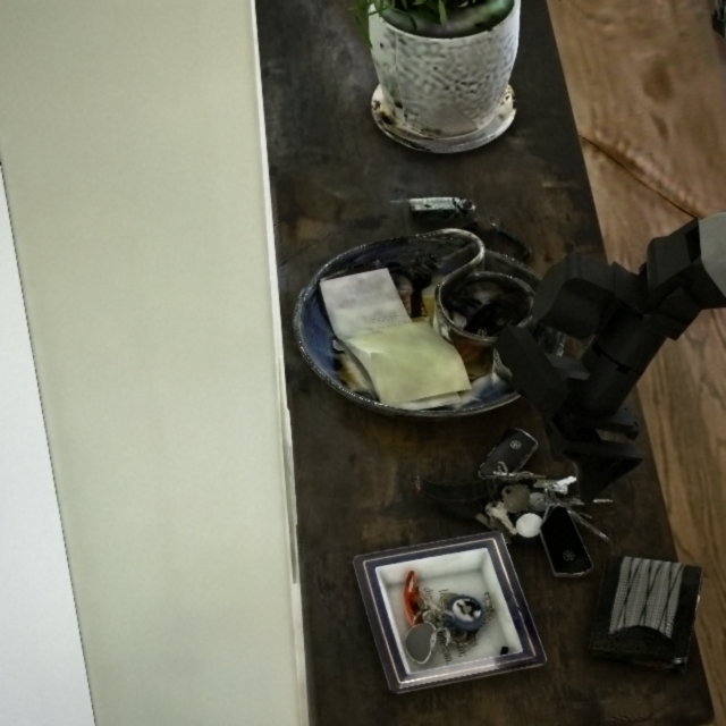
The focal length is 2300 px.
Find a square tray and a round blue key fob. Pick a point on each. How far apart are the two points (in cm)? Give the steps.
Square tray: pixel (490, 565), depth ≈ 213.4 cm
Round blue key fob: pixel (456, 609), depth ≈ 209.7 cm
Gap across the image ≈ 5.0 cm
Depth gap = 213.4 − 209.7 = 3.7 cm
Straight-line distance = √(gap across the image² + depth gap²) = √(5.0² + 3.7²) = 6.2 cm
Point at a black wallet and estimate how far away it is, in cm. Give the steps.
Position in the image: (656, 622)
Opposite edges: (597, 603), (694, 621)
Size in pixels = √((694 − 597)² + (621 − 603)²) = 99 px
True size ≈ 9.1 cm
Depth = focal length × true size / size in pixels = 2300 × 9.1 / 99 = 211.4 cm
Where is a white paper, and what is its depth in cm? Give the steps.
Position in the image: (344, 301)
Opposite edges: (327, 312), (397, 293)
Size in pixels = √((397 − 327)² + (312 − 293)²) = 73 px
True size ≈ 8.0 cm
Depth = focal length × true size / size in pixels = 2300 × 8.0 / 73 = 252.1 cm
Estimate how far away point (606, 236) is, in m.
3.660
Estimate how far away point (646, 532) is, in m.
2.190
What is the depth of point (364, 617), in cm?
212.2
